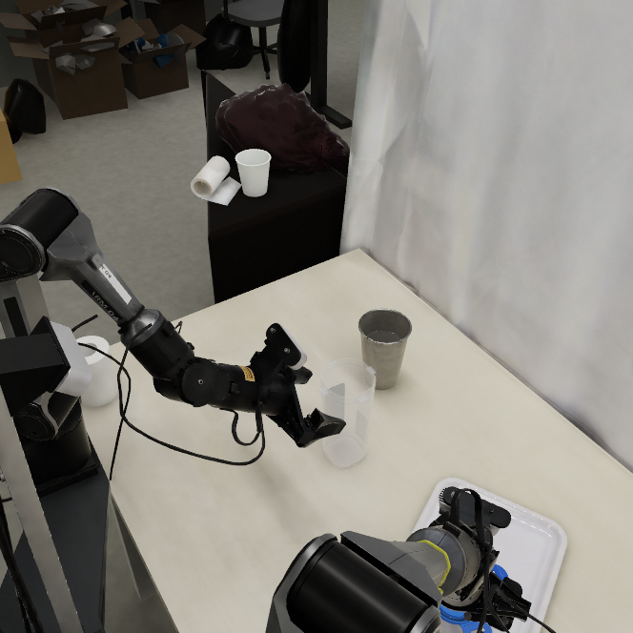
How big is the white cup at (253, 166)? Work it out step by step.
Actual span ≈ 10.3 cm
Edges: (253, 148), (253, 196)
Span in the image = 196 − 148 = 48 px
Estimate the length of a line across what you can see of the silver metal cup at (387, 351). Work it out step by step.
Actual span ≈ 14.1 cm
Edges: (382, 308), (392, 387)
Span in the image = √((392 − 382)² + (387 − 308)²) = 80 px
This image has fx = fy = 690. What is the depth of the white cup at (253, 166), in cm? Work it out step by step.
Depth = focal length × actual span / span in the image = 690 × 10.3 / 48 = 148.1 cm
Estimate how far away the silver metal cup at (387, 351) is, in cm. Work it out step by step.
Depth = focal length × actual span / span in the image = 690 × 14.1 / 80 = 121.6 cm
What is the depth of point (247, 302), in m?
1.39
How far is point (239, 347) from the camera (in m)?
1.29
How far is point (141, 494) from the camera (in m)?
1.04
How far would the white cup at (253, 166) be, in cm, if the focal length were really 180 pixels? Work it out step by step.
Depth = focal length × actual span / span in the image = 180 × 10.3 / 48 = 38.6 cm
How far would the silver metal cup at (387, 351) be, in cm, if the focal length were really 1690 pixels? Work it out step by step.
Depth = focal length × actual span / span in the image = 1690 × 14.1 / 80 = 297.9 cm
